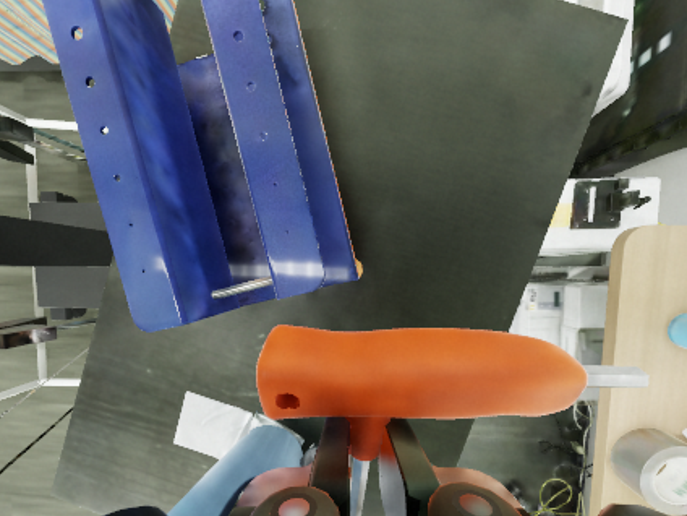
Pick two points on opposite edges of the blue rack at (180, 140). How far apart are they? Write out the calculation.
Physical span: about 12.2 cm
Edges: (86, 157), (315, 96)
Span in the image = sqrt((315 - 86)^2 + (157 - 96)^2) = 237 px
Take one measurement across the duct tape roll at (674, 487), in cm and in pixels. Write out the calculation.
Physical span: about 11.4 cm
Edges: (647, 502), (680, 439)
Span in the image = sqrt((680 - 647)^2 + (502 - 439)^2) = 71 px
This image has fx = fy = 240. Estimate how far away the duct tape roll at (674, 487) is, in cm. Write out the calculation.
Distance = focal length * physical span / span in the image = 240 * 11.4 / 71 = 38.5 cm
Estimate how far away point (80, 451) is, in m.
0.208
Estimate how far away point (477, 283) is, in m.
0.183
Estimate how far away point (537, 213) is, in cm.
17.8
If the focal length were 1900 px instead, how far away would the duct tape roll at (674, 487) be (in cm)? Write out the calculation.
Distance = focal length * physical span / span in the image = 1900 * 11.4 / 71 = 305.1 cm
